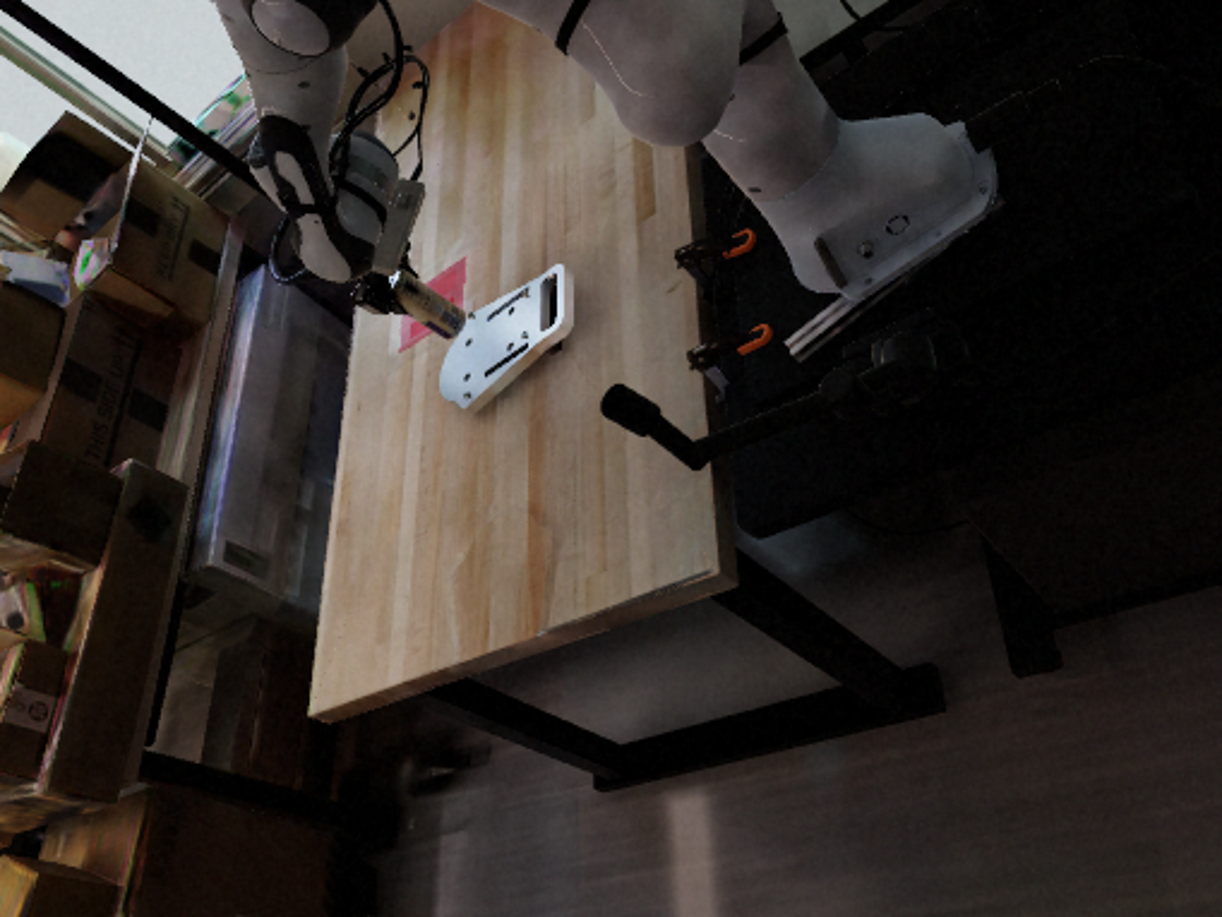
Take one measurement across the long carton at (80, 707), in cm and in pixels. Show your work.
Real size ≈ 77.1 cm
Edges: (23, 830), (185, 485)
Apparent size = sqrt((185 - 23)^2 + (830 - 485)^2) = 381 px
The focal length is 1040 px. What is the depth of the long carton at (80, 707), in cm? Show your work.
Distance from the camera = focal length * real size / apparent size = 1040 * 77.1 / 381 = 210.5 cm
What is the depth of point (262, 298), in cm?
255.8
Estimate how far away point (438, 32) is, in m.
2.23
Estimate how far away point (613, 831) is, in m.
2.08
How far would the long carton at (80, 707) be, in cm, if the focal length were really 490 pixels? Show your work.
Distance from the camera = focal length * real size / apparent size = 490 * 77.1 / 381 = 99.2 cm
